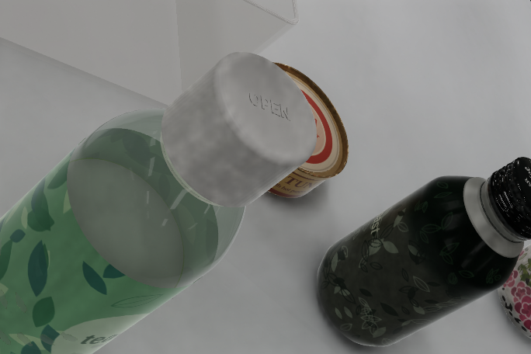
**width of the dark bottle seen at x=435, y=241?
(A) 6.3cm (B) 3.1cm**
(A)

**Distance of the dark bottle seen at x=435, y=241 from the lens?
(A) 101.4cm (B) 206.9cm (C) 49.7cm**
(C)

